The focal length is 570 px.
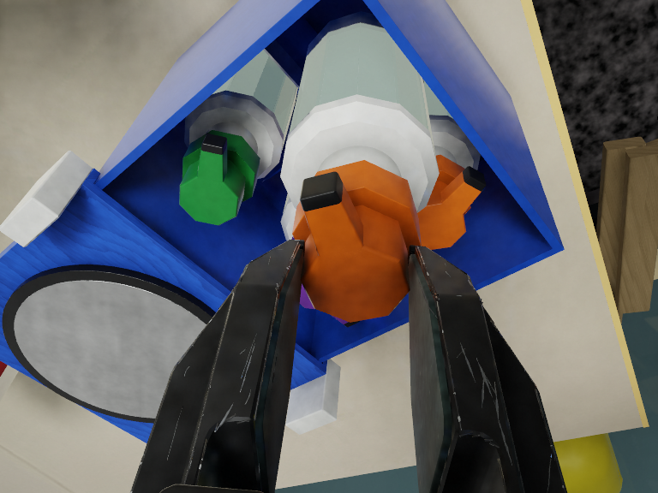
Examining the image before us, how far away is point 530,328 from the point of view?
15.63 inches

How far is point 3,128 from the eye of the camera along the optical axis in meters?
0.324

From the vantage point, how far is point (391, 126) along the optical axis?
13.4cm

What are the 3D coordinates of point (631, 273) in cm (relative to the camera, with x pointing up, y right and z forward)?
(-4.2, 47.3, 88.5)

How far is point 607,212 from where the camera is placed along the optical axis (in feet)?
2.769

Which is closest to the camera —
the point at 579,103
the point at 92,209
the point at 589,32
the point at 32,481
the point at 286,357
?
the point at 286,357

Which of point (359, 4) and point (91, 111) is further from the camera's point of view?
point (91, 111)

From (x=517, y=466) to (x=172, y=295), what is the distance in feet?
0.558

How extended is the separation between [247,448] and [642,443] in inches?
38.90

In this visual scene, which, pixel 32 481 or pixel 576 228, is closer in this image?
pixel 576 228

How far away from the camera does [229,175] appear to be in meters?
0.200

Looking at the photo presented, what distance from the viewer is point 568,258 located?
1.156ft

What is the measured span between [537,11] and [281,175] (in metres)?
1.005

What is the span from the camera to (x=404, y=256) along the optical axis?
0.390 feet

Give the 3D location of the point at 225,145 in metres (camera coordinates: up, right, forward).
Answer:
(0.034, -0.035, 0.190)

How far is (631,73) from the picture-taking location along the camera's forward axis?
1.049 meters

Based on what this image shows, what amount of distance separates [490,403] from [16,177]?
0.351 metres
